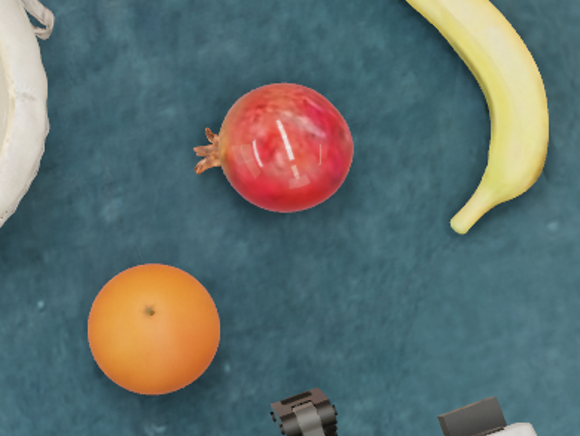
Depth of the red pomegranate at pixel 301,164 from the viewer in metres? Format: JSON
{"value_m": 1.54}
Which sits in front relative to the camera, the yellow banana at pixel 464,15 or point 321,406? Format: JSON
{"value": "point 321,406"}
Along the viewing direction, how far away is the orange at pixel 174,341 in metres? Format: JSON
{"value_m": 1.52}
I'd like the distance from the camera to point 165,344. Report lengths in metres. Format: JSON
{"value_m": 1.52}
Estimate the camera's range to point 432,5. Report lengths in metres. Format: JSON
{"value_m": 1.59}
